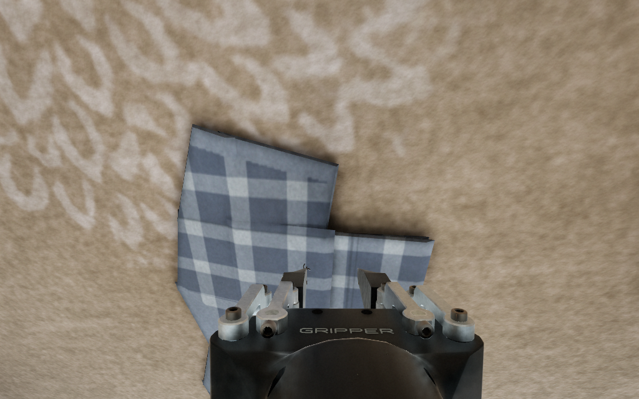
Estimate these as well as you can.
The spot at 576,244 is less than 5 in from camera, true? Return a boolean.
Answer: False
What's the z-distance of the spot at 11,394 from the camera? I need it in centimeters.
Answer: About 48 cm
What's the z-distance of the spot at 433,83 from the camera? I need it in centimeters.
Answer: About 18 cm
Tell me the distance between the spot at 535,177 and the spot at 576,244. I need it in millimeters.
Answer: About 66 mm
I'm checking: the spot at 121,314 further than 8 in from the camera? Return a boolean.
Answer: True
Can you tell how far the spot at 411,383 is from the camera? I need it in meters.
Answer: About 0.07 m
